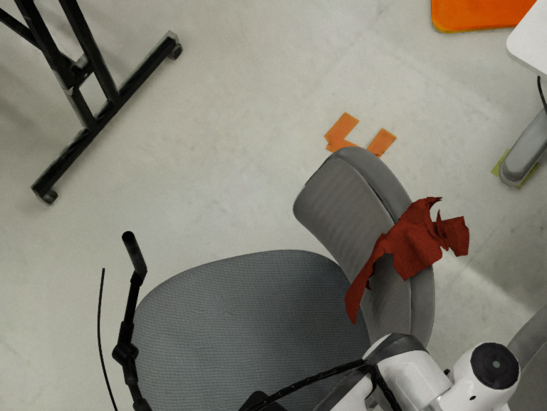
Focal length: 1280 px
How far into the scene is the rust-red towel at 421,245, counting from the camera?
The depth is 2.11 m.

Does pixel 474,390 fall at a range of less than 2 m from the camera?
Yes.

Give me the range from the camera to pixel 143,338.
2.60 m, roughly.

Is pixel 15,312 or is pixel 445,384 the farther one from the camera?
Pixel 15,312, I'd say.

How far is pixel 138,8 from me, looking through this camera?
Roughly 3.59 m from the viewpoint.

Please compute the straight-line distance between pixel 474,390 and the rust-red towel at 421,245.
Just about 0.46 m.

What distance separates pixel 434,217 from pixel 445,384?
Close to 1.54 m.

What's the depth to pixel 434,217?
Close to 3.23 m.

